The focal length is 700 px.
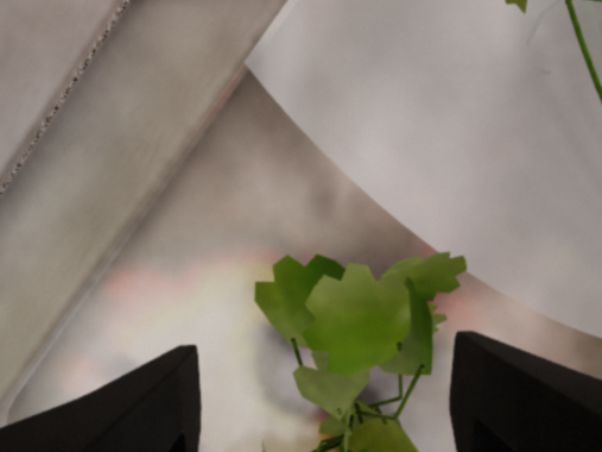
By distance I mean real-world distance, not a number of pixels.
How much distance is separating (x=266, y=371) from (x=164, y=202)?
43 mm

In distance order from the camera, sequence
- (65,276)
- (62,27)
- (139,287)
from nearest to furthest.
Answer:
(62,27), (65,276), (139,287)

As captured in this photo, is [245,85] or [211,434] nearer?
[245,85]

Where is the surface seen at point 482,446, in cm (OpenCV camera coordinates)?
(2.5, 3.0, 9.6)

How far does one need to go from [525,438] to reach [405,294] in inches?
1.96

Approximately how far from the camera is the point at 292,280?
134 millimetres

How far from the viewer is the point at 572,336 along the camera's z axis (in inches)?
6.33

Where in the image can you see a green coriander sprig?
(574, 14)

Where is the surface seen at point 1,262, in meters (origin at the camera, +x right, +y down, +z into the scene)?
(-0.048, 0.006, 0.113)

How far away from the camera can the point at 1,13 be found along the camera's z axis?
0.092 meters

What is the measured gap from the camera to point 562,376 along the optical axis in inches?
2.95

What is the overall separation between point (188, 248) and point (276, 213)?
19mm

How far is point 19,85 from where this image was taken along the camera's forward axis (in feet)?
0.311

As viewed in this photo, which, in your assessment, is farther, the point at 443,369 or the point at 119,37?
the point at 443,369

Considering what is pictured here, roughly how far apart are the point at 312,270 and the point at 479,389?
47mm

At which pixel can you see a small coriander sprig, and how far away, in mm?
(319,302), 129 mm

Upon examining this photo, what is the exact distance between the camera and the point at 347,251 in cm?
14.4

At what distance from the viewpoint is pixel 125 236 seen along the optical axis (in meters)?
0.134

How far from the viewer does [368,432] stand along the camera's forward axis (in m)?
0.149
